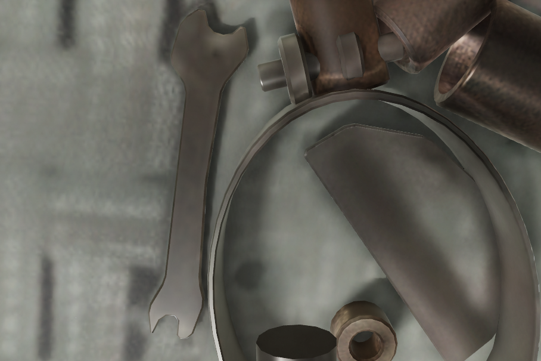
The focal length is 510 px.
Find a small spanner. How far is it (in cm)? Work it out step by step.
Location: (193, 52)
Endpoints: (163, 317), (213, 31)
Span in the image = sqrt((213 - 163)**2 + (317 - 31)**2) = 290 px
True span ~ 10.2 cm
Distance = focal length * true span / span in the image = 510 * 10.2 / 290 = 17.9 cm
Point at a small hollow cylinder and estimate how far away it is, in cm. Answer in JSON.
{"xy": [371, 349], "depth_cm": 18.9}
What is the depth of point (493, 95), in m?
0.157
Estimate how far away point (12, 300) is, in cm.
17.9
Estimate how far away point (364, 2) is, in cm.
15.5
